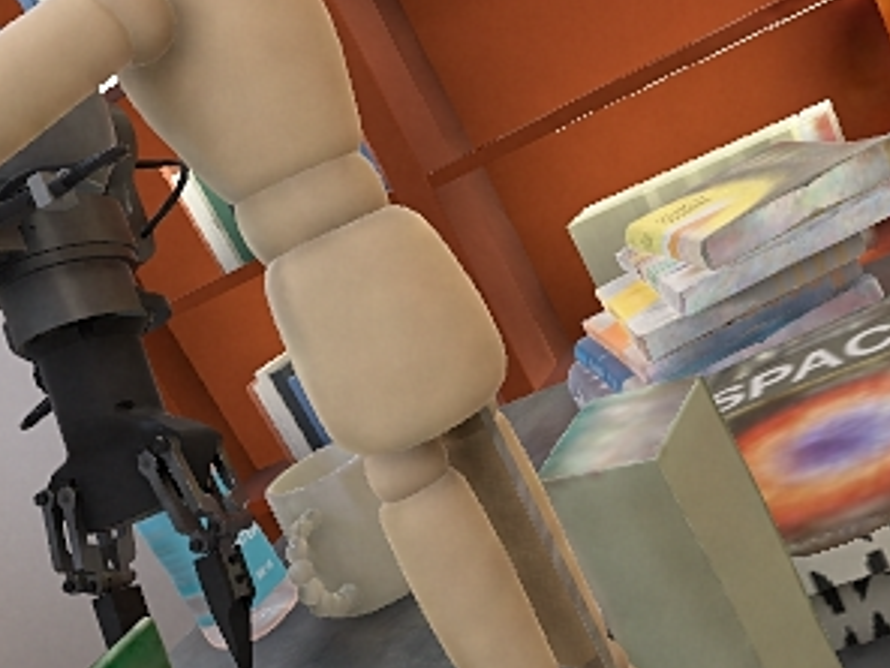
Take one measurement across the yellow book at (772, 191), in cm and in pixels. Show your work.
Physical size ≈ 16.9 cm
Edge pixels: (653, 255), (879, 135)
Size in the image = √((879 - 653)² + (255 - 135)²) = 256 px
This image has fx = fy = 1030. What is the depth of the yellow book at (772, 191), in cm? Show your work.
Distance = focal length · physical size / size in the image = 1030 · 16.9 / 256 = 68.0 cm
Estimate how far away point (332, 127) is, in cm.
18.7
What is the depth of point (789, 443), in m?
0.45
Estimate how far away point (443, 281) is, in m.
0.19
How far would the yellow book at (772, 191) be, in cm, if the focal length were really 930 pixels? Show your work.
Distance = focal length · physical size / size in the image = 930 · 16.9 / 256 = 61.4 cm
